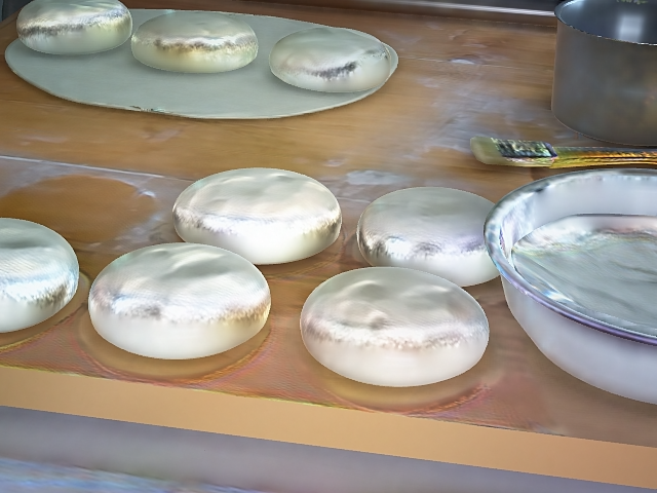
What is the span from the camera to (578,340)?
636 mm

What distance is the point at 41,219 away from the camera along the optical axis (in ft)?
2.738

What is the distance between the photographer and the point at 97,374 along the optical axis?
2.202 feet

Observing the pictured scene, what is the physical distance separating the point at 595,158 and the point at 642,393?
12.75 inches

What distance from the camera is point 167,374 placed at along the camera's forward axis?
2.209 feet

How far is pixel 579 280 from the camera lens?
0.716 metres

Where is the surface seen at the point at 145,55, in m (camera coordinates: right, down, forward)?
(-0.154, -0.160, 1.089)

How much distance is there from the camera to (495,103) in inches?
41.51

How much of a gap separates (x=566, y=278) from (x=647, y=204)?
97 millimetres

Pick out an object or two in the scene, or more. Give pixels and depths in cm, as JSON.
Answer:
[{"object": "yellow brush", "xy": [530, 154], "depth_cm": 93.0}]

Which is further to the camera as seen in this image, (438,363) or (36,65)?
(36,65)

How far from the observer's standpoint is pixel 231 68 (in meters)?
1.091

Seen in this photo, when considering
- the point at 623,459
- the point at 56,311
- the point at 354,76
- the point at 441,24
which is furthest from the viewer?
the point at 441,24

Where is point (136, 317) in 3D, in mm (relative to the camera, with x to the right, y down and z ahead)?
(-101, 37, 677)

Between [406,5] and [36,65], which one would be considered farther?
[406,5]

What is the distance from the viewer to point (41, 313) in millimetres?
709

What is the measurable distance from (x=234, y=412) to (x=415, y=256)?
153mm

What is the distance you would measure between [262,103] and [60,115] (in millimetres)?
157
